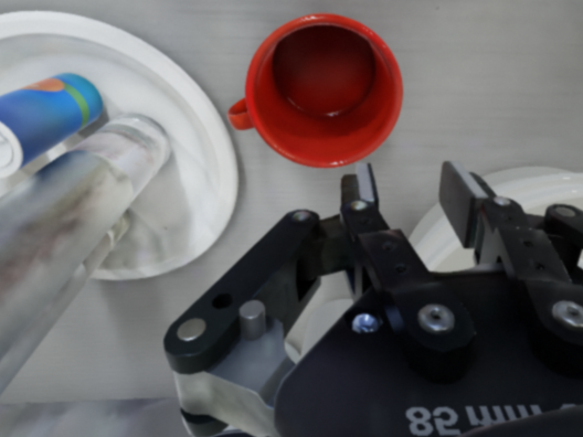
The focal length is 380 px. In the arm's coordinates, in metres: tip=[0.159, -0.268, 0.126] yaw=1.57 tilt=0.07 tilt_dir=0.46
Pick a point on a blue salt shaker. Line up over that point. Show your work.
Blue salt shaker: at (45, 121)
Spot straight below the gripper: (382, 126)
Offset right in the image: about -0.204 m
Offset up in the image: about 0.003 m
Image right, in the arm's axes = (cos(yaw), sin(yaw)) = (cos(1.57), sin(1.57)) = (0.001, 1.000)
Image up, in the arm's axes = (-sin(yaw), cos(yaw)) = (-1.000, 0.001)
Move = offset right * image right + offset up * image up = -0.204 * (0.001, 1.000) + 0.003 * (-1.000, 0.001) = (-0.003, -0.204) m
Goal = tip + move = (0.159, -0.268) + (-0.003, -0.204) = (0.156, -0.472) m
Distance to move = sqrt((-0.003)^2 + (-0.204)^2) = 0.204 m
Lined up already (within 0.02 m)? 0.204 >= 0.02, so no
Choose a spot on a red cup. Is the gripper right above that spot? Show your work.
Red cup: at (317, 76)
Spot straight below the gripper: (382, 126)
Offset right in the image: about -0.040 m
Offset up in the image: about 0.013 m
Image right, in the arm's axes = (cos(yaw), sin(yaw)) = (cos(1.57), sin(1.57)) = (0.001, 1.000)
Image up, in the arm's axes = (-sin(yaw), cos(yaw)) = (-1.000, 0.001)
Move = offset right * image right + offset up * image up = -0.040 * (0.001, 1.000) + 0.013 * (-1.000, 0.001) = (-0.013, -0.040) m
Goal = tip + move = (0.159, -0.268) + (-0.013, -0.040) = (0.146, -0.308) m
Distance to move = sqrt((-0.013)^2 + (-0.040)^2) = 0.042 m
Lined up (within 0.02 m)? 0.042 >= 0.02, so no
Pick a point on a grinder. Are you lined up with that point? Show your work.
Grinder: at (126, 138)
Spot straight below the gripper: (382, 126)
Offset right in the image: about -0.171 m
Offset up in the image: about -0.018 m
Image right, in the arm's axes = (cos(yaw), sin(yaw)) = (cos(1.57), sin(1.57)) = (0.001, 1.000)
Image up, in the arm's axes = (-sin(yaw), cos(yaw)) = (-1.000, 0.001)
Move = offset right * image right + offset up * image up = -0.171 * (0.001, 1.000) + (-0.018) * (-1.000, 0.001) = (0.018, -0.171) m
Goal = tip + move = (0.159, -0.268) + (0.018, -0.171) = (0.177, -0.439) m
Distance to move = sqrt(0.018^2 + (-0.171)^2) = 0.172 m
Lined up (within 0.02 m)? 0.172 >= 0.02, so no
